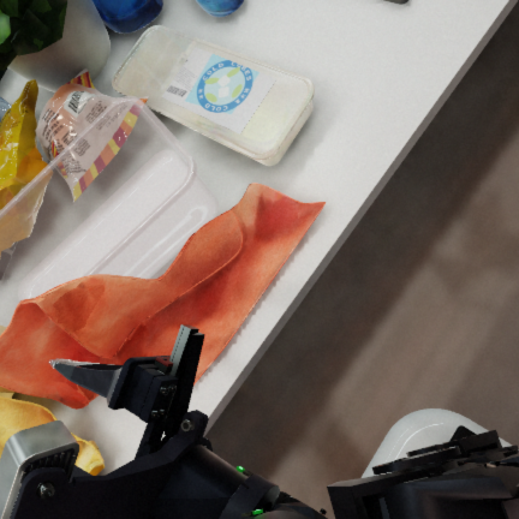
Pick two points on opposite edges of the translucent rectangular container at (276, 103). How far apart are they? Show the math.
True size ≈ 10.1 cm
Edge pixels: (194, 129), (233, 50)
Size in the image = √((233 − 194)² + (129 − 50)²) = 88 px
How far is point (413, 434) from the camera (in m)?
0.437
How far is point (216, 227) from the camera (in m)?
0.528
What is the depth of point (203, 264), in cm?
51.3
